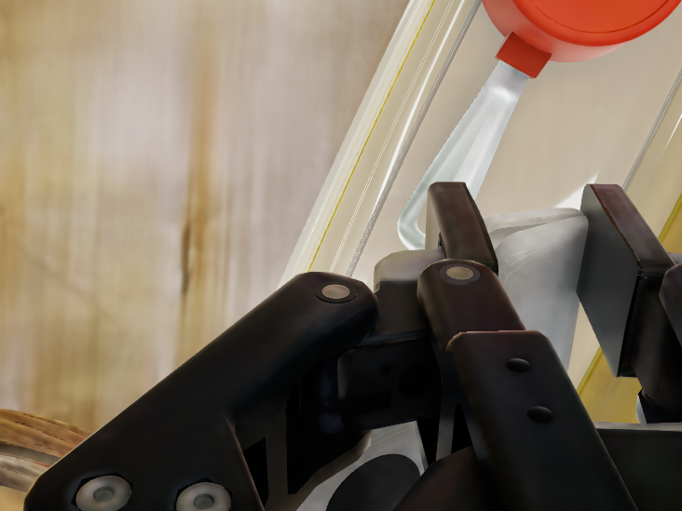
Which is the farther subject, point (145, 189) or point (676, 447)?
point (145, 189)

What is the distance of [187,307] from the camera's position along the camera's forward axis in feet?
0.966

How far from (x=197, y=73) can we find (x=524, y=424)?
22.7 centimetres

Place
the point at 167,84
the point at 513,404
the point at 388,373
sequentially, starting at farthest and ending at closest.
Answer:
the point at 167,84
the point at 388,373
the point at 513,404

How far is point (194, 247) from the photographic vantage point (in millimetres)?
292

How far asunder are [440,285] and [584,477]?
45 millimetres

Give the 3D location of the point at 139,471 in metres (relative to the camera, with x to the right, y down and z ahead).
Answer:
(-0.020, 0.022, 0.084)

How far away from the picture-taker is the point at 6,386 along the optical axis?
0.970ft

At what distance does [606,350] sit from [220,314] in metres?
0.171

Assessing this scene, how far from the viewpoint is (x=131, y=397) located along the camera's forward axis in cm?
29.7

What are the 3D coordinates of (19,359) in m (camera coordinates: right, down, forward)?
(-0.114, 0.037, 0.295)

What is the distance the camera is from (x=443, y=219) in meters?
0.149

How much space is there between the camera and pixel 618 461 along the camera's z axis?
0.304 ft

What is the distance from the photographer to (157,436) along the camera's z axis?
90mm

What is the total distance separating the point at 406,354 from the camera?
0.120m

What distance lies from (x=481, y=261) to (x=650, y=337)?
0.093ft

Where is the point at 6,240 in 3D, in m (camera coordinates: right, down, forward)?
(-0.117, -0.005, 0.291)

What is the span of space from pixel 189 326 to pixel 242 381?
201 millimetres

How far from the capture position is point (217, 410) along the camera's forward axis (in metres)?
0.093

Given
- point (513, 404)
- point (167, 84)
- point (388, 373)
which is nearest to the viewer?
point (513, 404)

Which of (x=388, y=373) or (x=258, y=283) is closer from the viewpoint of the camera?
(x=388, y=373)

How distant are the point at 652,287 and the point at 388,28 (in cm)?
17.8
